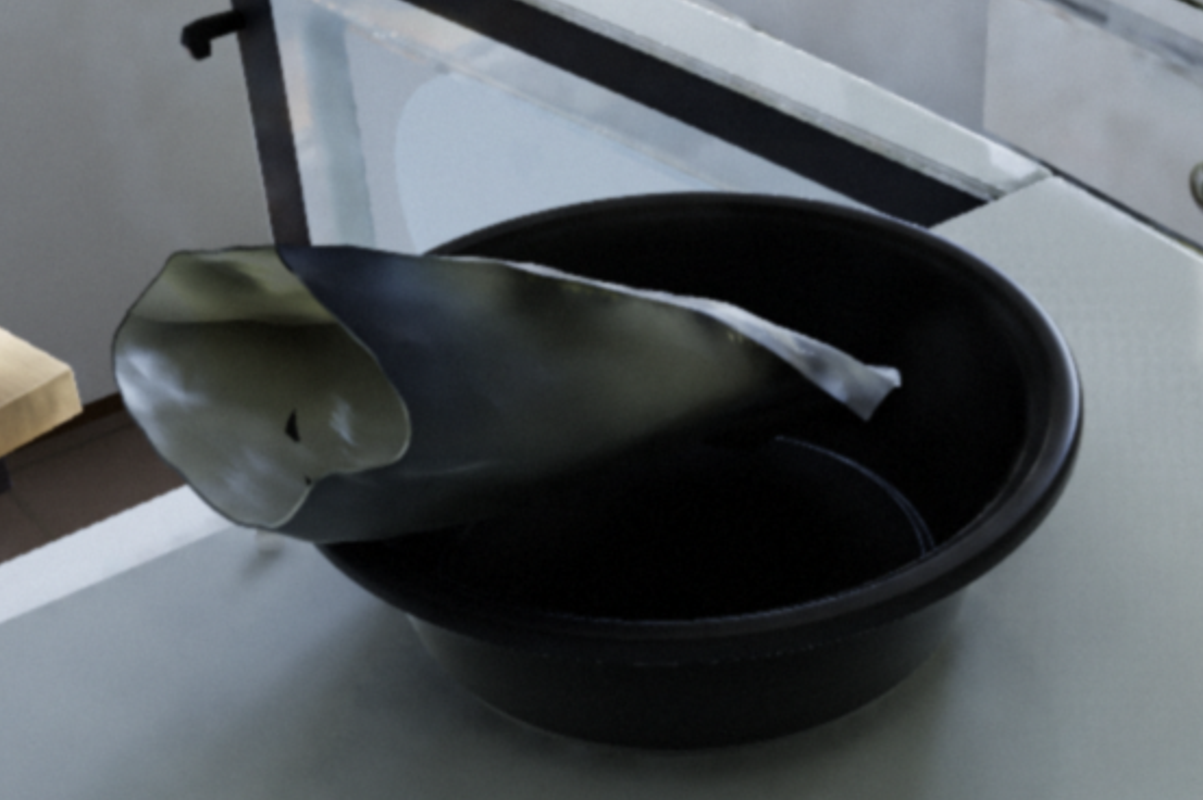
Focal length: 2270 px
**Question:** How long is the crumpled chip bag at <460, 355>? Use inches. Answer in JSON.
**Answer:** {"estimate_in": 6.5}

